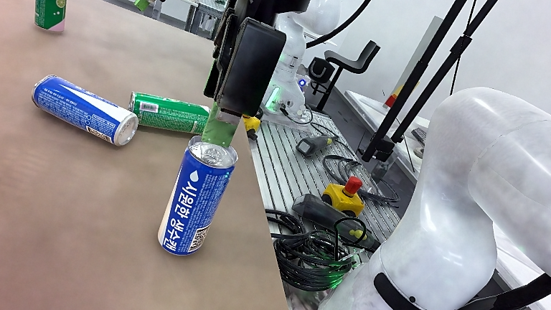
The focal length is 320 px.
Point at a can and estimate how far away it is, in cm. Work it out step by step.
Location: (179, 235)
Edge pixels: (172, 189), (218, 205)
Apparent size = √((218 − 172)² + (205 − 189)²) = 49 px
Actual size ≈ 5.0 cm
Distance from the camera = focal length × actual size ÷ apparent size = 320 × 5.0 ÷ 49 = 32.7 cm
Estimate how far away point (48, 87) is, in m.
0.440
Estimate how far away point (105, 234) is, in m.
0.344
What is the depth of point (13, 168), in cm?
36.5
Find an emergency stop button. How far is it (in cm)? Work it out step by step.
Location: (344, 204)
Edge pixels: (330, 183), (362, 202)
Apparent size = √((362 − 330)² + (202 − 183)²) = 37 px
Actual size ≈ 8.9 cm
Distance from the camera = focal length × actual size ÷ apparent size = 320 × 8.9 ÷ 37 = 77.0 cm
